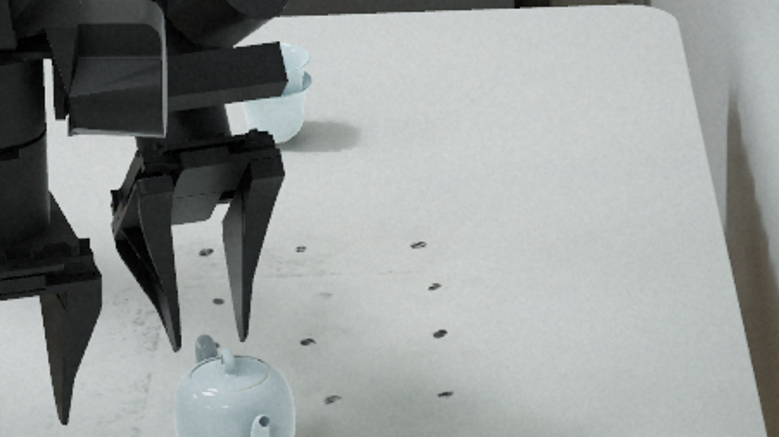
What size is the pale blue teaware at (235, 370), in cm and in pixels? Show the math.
Physical size ≈ 4.4 cm
Edges: (195, 370), (269, 370)
Size in pixels = 269 - 195 = 74 px
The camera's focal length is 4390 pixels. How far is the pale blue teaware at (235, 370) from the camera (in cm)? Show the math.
Depth = focal length · physical size / size in pixels = 4390 · 4.4 / 74 = 261.0 cm
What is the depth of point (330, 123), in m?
3.105
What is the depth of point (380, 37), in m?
3.248
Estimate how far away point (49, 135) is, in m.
3.107
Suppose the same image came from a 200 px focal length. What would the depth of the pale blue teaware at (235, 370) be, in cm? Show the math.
Depth = focal length · physical size / size in pixels = 200 · 4.4 / 74 = 11.9 cm
